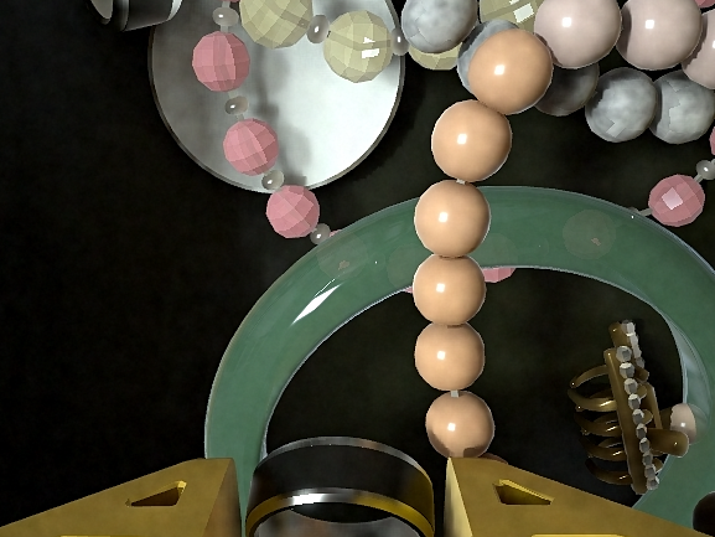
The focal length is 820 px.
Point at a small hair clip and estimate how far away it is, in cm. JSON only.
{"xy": [636, 427], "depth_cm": 10.9}
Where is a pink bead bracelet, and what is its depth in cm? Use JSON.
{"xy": [298, 212], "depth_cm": 10.1}
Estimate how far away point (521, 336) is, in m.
0.118
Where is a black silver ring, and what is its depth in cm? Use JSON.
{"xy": [273, 536], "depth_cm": 9.6}
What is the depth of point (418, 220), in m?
0.087
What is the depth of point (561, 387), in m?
0.121
